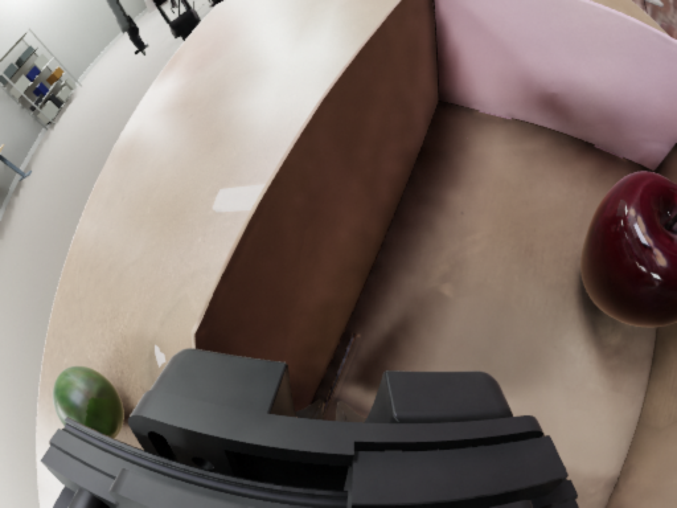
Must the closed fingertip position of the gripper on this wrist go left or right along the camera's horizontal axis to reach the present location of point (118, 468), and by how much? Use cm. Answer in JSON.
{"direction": "left", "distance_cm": 2.6}

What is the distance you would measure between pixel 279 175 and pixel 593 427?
0.207 m

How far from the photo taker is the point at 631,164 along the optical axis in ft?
0.549

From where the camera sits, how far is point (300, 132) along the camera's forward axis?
9.1 centimetres

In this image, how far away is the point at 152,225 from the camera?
0.863 ft

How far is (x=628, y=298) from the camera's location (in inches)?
3.67

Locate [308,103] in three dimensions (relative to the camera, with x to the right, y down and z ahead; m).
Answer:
(-0.028, -0.142, 0.272)

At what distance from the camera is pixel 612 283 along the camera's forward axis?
0.332ft

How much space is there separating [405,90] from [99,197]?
38.2cm

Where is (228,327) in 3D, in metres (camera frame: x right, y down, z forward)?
(-0.032, 0.021, 0.085)

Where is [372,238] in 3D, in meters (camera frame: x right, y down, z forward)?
(0.019, -0.009, 0.174)

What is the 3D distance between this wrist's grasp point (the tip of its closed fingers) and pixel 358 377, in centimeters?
2.7

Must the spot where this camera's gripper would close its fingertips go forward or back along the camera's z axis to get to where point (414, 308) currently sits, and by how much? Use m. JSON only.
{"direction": "forward", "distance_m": 0.028}

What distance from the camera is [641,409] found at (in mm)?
109

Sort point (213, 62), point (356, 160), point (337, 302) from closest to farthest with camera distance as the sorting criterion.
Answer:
point (356, 160) < point (337, 302) < point (213, 62)

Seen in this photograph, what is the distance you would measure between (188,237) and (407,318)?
188 mm

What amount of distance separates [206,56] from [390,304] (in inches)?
18.41

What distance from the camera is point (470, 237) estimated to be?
182 mm

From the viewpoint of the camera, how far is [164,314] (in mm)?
220

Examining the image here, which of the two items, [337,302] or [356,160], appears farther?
[337,302]

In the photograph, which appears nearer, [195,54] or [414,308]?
[414,308]

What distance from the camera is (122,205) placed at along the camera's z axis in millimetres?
293

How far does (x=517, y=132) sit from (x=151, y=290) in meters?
0.325

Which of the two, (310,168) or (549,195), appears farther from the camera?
(549,195)

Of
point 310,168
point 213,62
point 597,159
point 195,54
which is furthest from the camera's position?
point 195,54

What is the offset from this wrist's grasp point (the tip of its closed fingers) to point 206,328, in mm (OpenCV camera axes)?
(-31, -58, -69)

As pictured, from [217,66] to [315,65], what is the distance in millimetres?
168
